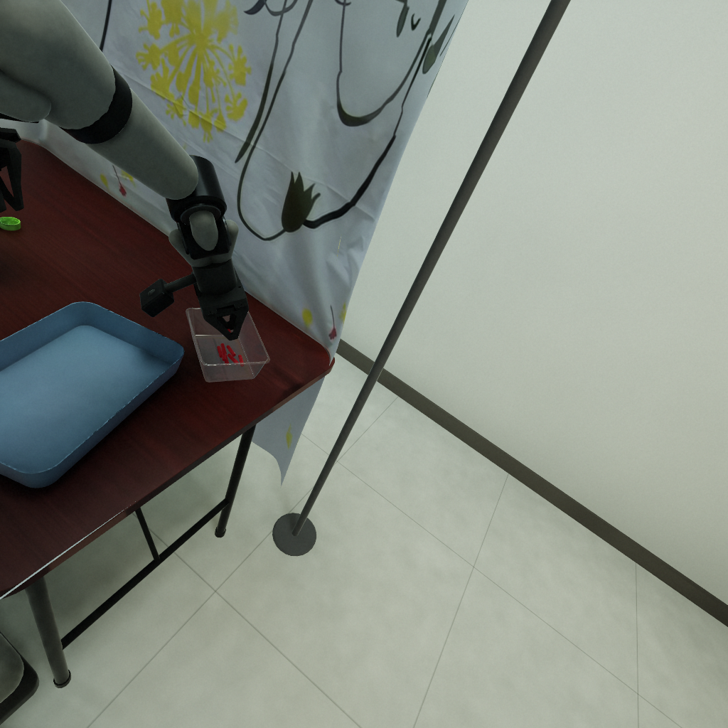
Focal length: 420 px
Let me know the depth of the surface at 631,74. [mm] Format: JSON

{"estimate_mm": 1157}

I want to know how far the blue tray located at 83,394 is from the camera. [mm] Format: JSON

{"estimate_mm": 567}

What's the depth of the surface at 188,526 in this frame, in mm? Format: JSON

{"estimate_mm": 1216}

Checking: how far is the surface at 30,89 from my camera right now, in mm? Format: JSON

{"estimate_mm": 274}

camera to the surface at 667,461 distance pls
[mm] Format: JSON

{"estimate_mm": 1517}

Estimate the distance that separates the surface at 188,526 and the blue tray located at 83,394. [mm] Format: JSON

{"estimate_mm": 789}

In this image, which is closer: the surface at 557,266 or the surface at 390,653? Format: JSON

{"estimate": "surface at 390,653"}

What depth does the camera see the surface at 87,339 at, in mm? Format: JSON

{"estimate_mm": 640}

